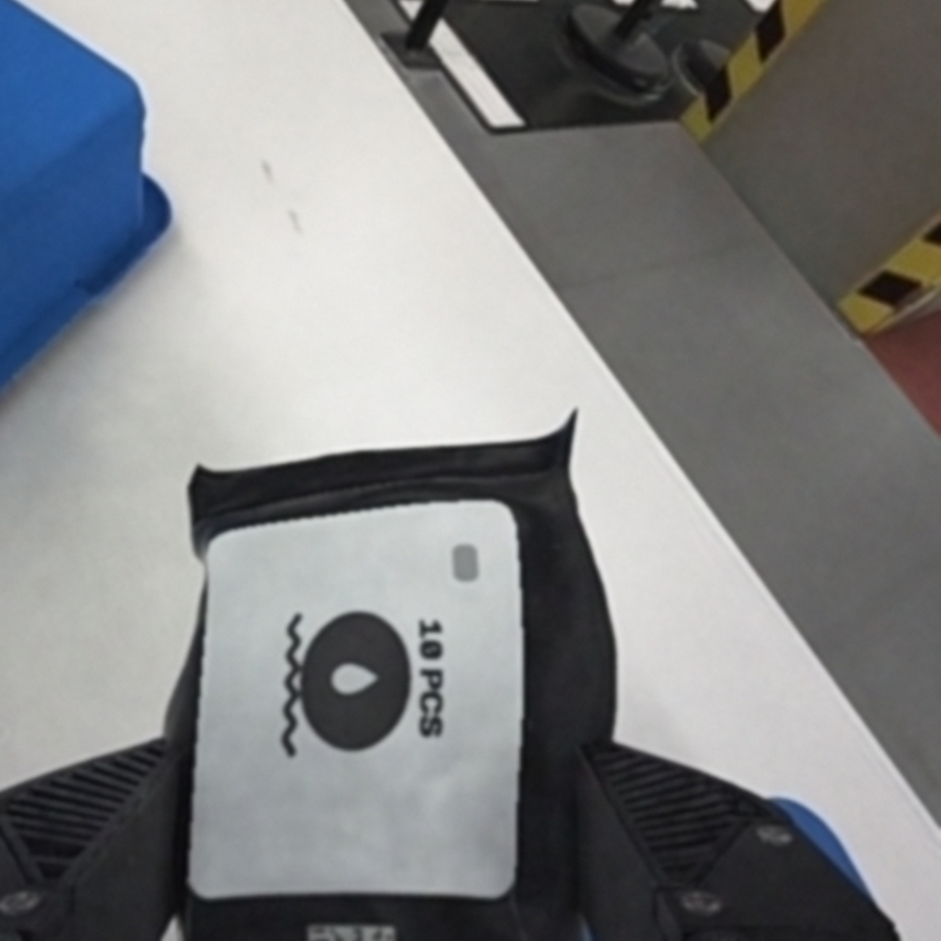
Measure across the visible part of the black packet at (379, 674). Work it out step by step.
Real size ≈ 7.7 cm
Edge pixels: (180, 674), (618, 674)
Size in the image = 618 − 180 = 438 px
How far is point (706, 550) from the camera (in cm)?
50.3
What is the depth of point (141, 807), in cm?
14.0
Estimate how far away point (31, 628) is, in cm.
33.3
